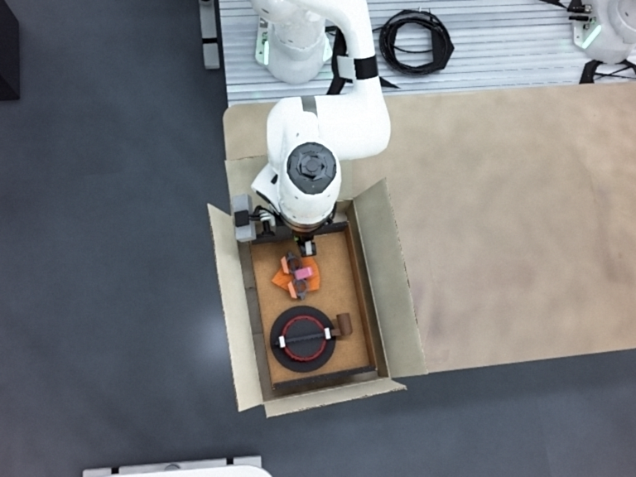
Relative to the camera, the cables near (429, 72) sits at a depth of 1.47 meters.
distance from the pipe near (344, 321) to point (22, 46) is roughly 1.82 meters
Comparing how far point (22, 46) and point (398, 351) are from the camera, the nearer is point (398, 351).
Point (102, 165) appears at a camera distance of 2.16 meters.
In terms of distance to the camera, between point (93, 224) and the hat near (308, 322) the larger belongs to point (93, 224).
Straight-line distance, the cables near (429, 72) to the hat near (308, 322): 0.73 meters.
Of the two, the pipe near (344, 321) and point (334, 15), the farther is the pipe near (344, 321).
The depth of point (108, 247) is 2.10 meters.
